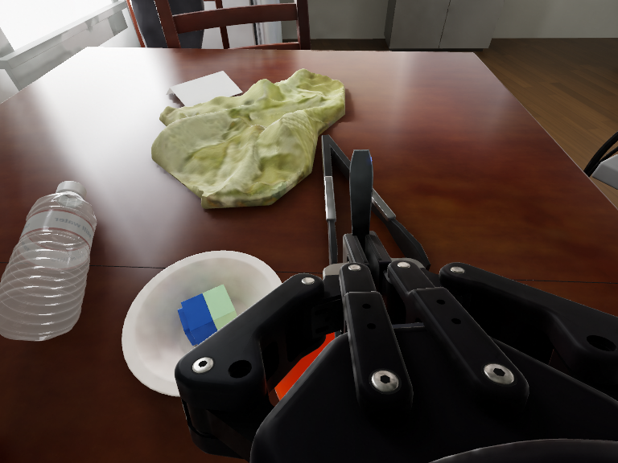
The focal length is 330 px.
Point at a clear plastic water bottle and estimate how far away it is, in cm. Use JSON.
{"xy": [35, 293], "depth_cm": 26.4}
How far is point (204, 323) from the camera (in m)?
0.268
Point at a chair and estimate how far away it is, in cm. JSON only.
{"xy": [301, 8], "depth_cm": 94.2}
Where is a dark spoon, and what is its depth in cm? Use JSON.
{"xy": [360, 216], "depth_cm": 15.8}
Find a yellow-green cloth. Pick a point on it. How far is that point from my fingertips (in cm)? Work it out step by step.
Where the fingertips would meet: at (358, 249), depth: about 17.1 cm
Yellow-green cloth: at (203, 151), depth: about 48.5 cm
Ahead = object depth - fingertip depth = 48.5 - 17.1 = 31.4 cm
Right of the fingertips: about -18.4 cm
Down from the fingertips: about -12.9 cm
Distance = sqrt(ahead^2 + right^2 + down^2) = sqrt(31.4^2 + (-18.4)^2 + (-12.9)^2) = 38.6 cm
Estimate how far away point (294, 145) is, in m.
0.455
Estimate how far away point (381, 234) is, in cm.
38.4
